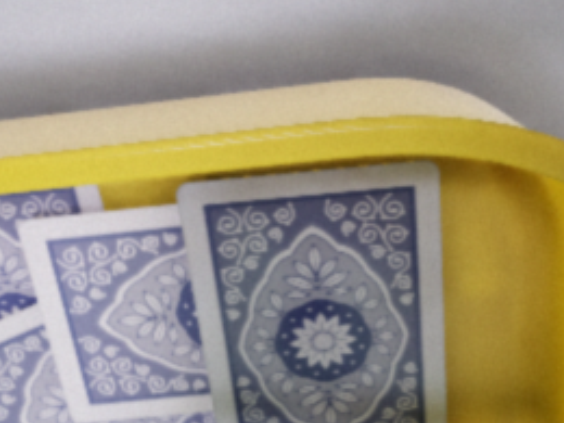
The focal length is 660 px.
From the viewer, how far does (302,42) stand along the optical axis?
136 millimetres

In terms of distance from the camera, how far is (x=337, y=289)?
0.153 meters

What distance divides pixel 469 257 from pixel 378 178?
30 millimetres

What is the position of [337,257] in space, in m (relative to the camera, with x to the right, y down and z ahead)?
(0.013, 0.010, 0.150)

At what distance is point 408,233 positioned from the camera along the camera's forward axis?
0.481 feet

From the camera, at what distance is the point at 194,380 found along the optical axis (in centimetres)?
16.7

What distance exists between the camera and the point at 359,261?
0.492 ft

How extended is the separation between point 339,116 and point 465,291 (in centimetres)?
7.6

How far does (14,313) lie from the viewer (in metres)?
0.163

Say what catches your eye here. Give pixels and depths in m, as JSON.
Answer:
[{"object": "blue backed playing card", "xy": [348, 328], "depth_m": 0.158}]

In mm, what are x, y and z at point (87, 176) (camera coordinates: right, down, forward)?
(-25, -5, 86)

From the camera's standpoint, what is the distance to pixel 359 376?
0.536 feet

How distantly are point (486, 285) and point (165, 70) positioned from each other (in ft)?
0.290

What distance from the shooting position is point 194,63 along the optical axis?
5.53 inches
